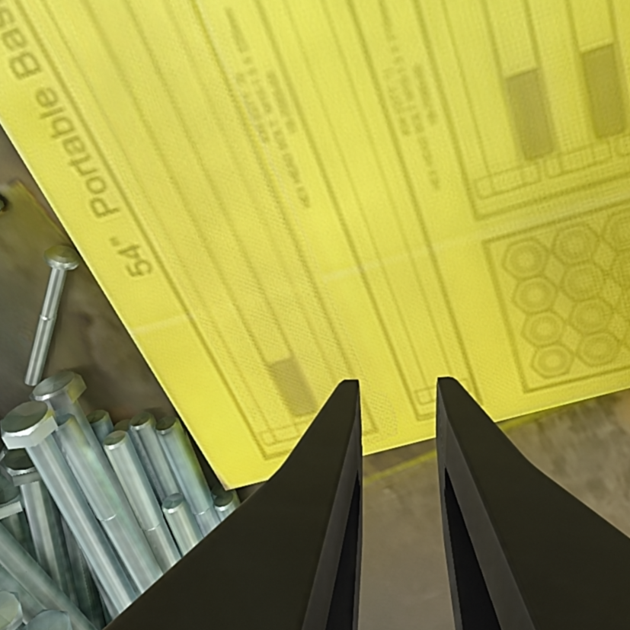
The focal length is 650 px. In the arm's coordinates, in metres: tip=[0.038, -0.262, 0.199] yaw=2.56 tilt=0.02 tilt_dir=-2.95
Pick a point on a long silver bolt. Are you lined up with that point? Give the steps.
Long silver bolt: at (78, 513)
Spot straight below the gripper: (384, 187)
Offset right in the picture ≈ -0.117 m
Offset up in the picture ≈ -0.117 m
Picture right, in the arm's axes = (cos(yaw), sin(yaw)) = (cos(2.56), sin(2.56)) = (-0.836, 0.549)
Picture up, in the arm's axes = (-sin(yaw), cos(yaw)) = (-0.549, -0.836)
Move = offset right * picture right + offset up * picture up = -0.117 * (-0.836, 0.549) + (-0.117) * (-0.549, -0.836) = (0.162, 0.034) m
New position = tip + move = (0.038, -0.262) + (0.162, 0.034) = (0.200, -0.228) m
Length of the move = sqrt(0.162^2 + 0.034^2) = 0.166 m
Lined up (within 0.02 m)? 0.166 >= 0.02, so no
